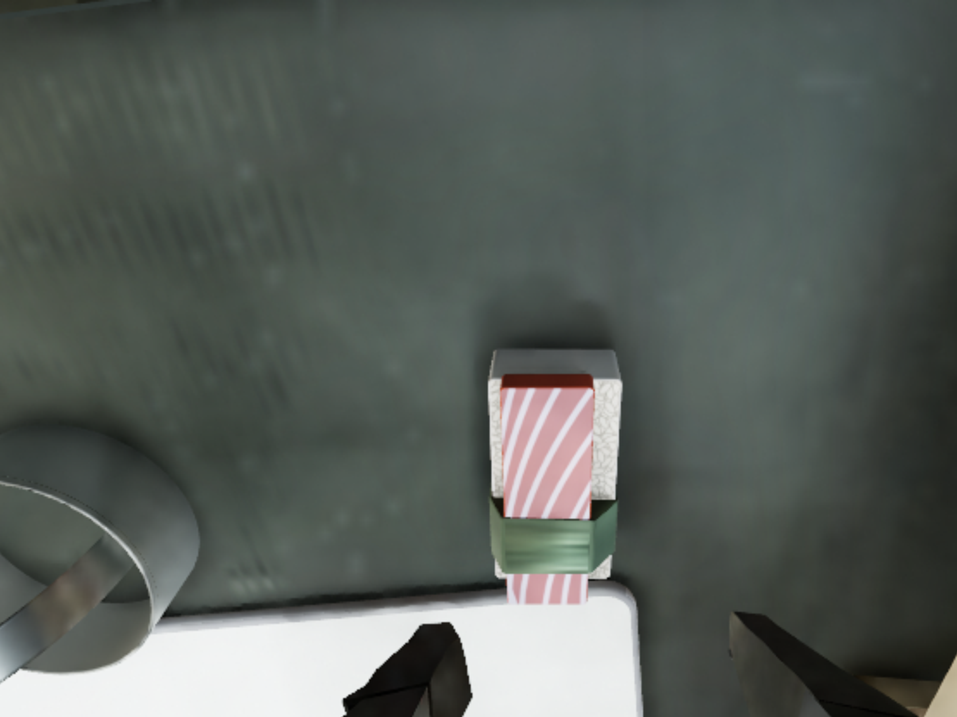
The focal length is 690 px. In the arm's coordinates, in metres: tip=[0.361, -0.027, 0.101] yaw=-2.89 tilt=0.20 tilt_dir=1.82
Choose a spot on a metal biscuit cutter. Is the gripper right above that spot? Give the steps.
Metal biscuit cutter: at (149, 504)
Where the gripper would land: (588, 511)
Error right in the image ≈ -0.138 m
Error up in the image ≈ -0.009 m
Image right, in the arm's axes = (cos(yaw), sin(yaw)) = (cos(-2.89), sin(-2.89)) = (-0.969, -0.249)
Image up, in the arm's axes = (-sin(yaw), cos(yaw)) = (0.249, -0.969)
Move = error right * image right + error up * image up = -0.138 * (-0.969, -0.249) + (-0.009) * (0.249, -0.969) = (0.131, 0.043) m
New position = tip + move = (0.361, -0.027) + (0.131, 0.043) = (0.492, 0.016) m
Length of the move = sqrt(0.131^2 + 0.043^2) = 0.138 m
Lined up (within 0.02 m)? 0.138 >= 0.02, so no
